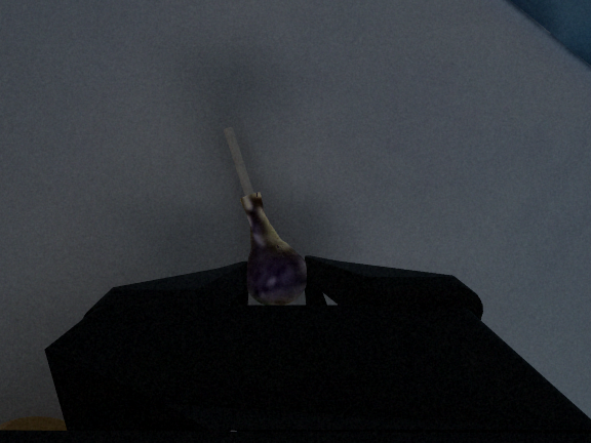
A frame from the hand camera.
The spot at 317,320 is less than 10 centimeters from camera, true?
yes
If I'm looking through this camera, how far away is the purple lollipop at pixel 286,280?
11.3 centimeters.
Is the spot at 549,389 more in the foreground than the spot at 324,269?
yes
What depth would a depth sensor at the camera report for the spot at 231,413?
It's roughly 3.2 centimeters from the lens.
I'm trying to figure out if the spot at 255,206 or the spot at 415,309 is closer to the camera. Which?
The spot at 415,309, by the look of it.
How far does the spot at 154,373 lie from the point of view of this shot?
Depth: 3.8 centimeters.
